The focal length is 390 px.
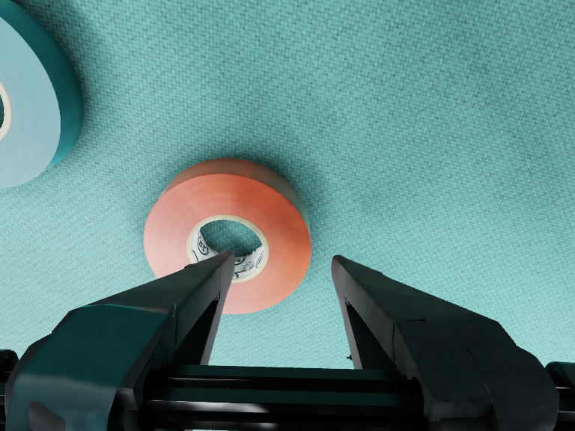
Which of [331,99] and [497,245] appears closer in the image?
[331,99]

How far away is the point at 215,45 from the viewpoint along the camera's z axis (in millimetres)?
149

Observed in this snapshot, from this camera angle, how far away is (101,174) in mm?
175

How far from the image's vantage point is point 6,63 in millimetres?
134

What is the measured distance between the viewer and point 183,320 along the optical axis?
10.0cm

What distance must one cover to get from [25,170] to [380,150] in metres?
0.146

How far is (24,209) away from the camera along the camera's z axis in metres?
0.183

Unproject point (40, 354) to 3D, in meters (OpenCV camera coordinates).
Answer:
(-0.051, 0.029, 0.080)

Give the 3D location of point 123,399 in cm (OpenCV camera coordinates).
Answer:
(-3.2, 3.6, 7.5)

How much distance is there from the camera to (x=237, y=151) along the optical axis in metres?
0.169

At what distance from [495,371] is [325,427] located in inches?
1.50

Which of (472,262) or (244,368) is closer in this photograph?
(244,368)

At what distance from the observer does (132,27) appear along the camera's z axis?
14.6 cm

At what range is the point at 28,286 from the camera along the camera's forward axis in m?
0.206

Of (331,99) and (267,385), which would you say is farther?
(331,99)

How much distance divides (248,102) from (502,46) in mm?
102

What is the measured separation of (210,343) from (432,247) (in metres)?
0.119

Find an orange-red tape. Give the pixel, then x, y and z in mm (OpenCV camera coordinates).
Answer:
[213, 194], at (-30, -8, 159)
